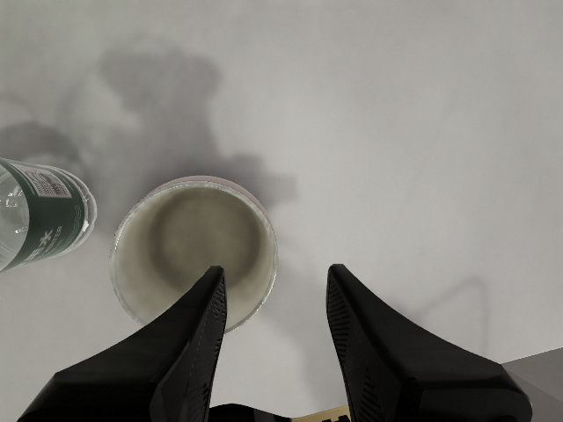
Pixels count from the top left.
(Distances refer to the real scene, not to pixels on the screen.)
From the spot at pixel <553, 323> to the spot at pixel <367, 176> it is 10.3 inches.
Between the spot at pixel <9, 55> and the spot at pixel <553, 323>, the one more in the foreground is the spot at pixel <9, 55>.
From where the picture was taken, the spot at pixel <427, 121> is about 10.3 inches away.
